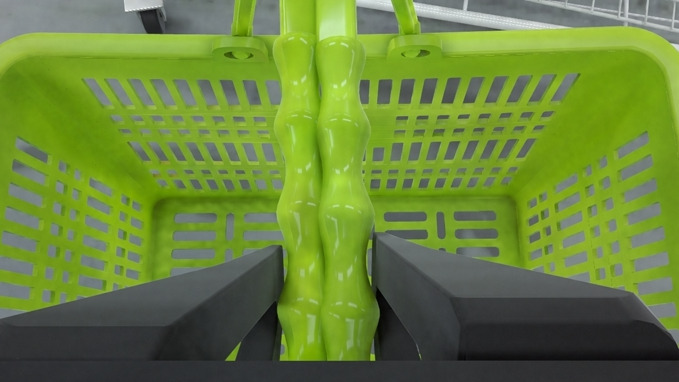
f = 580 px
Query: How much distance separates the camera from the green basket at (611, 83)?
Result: 306 millimetres
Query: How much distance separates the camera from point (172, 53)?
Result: 282 millimetres
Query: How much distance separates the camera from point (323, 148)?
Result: 118 millimetres
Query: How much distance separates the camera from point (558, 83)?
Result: 306 millimetres
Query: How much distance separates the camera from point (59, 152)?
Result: 326 millimetres
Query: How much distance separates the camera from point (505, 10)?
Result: 700 millimetres
